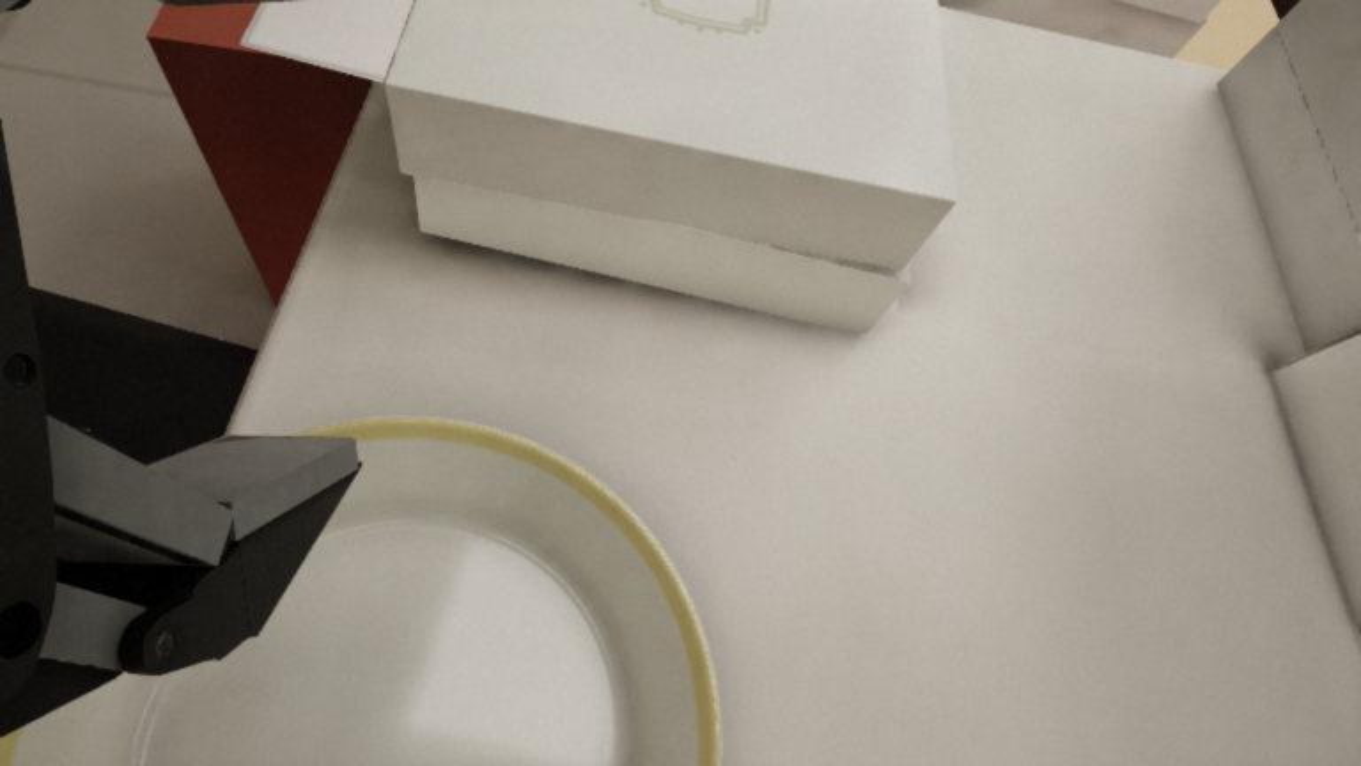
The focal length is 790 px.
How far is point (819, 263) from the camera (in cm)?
30.8
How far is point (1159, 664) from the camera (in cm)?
30.5
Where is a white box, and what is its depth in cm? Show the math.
Position in the image: (732, 263)
Edges: (418, 216), (898, 299)
Span in the image = √((898 - 418)² + (299 - 216)²) = 487 px
Physical span ≈ 19.5 cm
Distance = focal length × physical span / span in the image = 790 × 19.5 / 487 = 31.6 cm
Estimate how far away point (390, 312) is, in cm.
30.8
